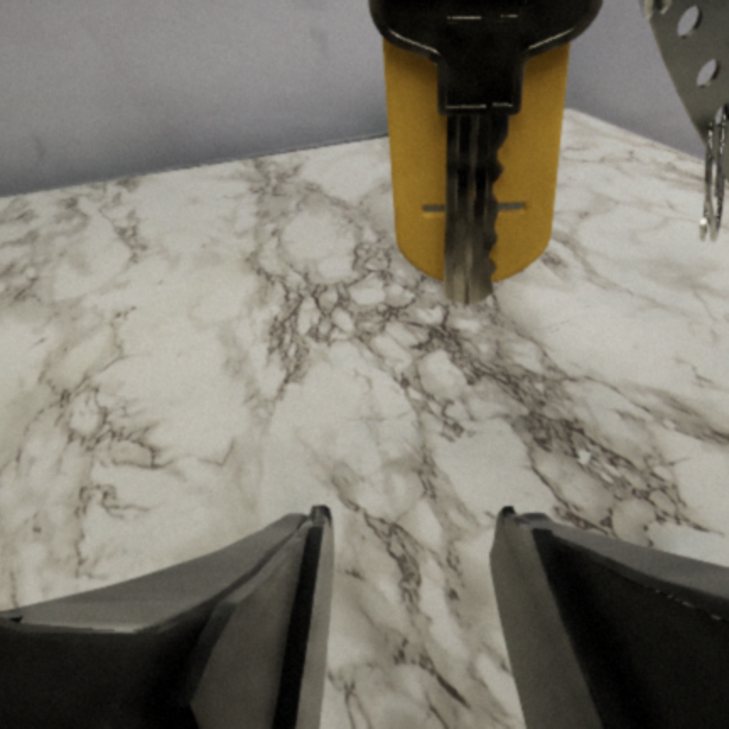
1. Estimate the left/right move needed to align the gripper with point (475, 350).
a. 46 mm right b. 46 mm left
a. 46 mm right
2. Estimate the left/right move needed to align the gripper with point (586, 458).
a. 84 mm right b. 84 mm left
a. 84 mm right
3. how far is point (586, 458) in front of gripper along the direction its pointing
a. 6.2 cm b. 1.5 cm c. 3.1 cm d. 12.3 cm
d. 12.3 cm
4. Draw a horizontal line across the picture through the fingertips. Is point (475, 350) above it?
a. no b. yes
b. yes
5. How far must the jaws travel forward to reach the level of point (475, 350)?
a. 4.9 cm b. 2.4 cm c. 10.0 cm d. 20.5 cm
d. 20.5 cm
